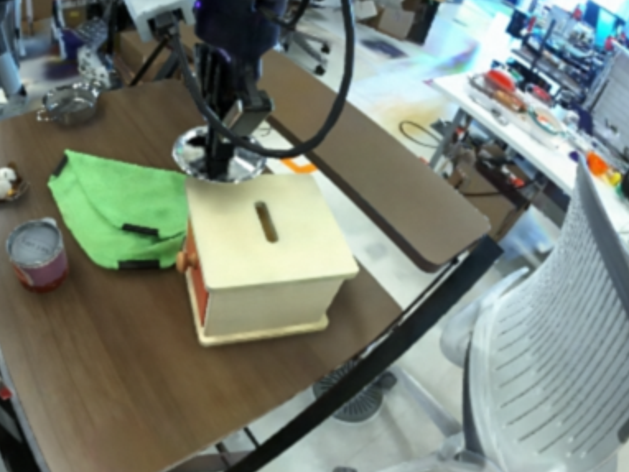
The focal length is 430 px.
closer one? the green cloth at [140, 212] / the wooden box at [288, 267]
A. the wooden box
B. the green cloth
A.
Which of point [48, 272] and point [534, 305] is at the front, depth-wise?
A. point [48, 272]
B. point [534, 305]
A.
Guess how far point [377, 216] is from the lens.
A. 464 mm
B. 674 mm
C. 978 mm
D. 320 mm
A.
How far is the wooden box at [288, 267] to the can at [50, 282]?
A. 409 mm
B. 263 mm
B.
